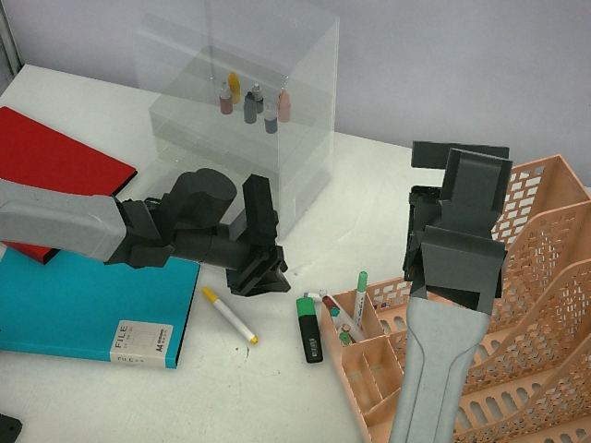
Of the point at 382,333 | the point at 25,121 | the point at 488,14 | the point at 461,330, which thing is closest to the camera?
the point at 461,330

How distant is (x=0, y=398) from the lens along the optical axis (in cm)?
119.4

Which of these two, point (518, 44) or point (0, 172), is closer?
point (518, 44)

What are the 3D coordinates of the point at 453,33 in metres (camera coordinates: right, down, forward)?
(0.244, -0.289, 1.324)

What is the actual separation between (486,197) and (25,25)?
115.7cm

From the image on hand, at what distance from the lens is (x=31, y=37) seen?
64.17 inches

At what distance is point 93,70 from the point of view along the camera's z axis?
5.399ft

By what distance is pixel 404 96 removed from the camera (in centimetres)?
144.9

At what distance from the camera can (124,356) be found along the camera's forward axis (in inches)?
47.87

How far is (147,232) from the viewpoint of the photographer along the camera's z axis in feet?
3.355

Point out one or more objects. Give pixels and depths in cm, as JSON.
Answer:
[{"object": "black marker", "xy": [311, 324], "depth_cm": 125.0}, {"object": "white pen", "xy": [223, 309], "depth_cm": 127.3}, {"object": "orange plastic desk file rack", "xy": [553, 197], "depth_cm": 115.2}]

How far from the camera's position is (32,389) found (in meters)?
1.203

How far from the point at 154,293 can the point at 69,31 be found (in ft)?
1.912

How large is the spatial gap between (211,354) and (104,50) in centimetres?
66.4

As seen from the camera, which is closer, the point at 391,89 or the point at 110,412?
the point at 110,412

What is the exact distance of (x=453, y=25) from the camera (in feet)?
4.305

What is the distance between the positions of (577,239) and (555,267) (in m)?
0.059

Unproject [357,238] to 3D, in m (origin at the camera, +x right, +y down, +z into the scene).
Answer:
(0.100, 0.027, 1.374)
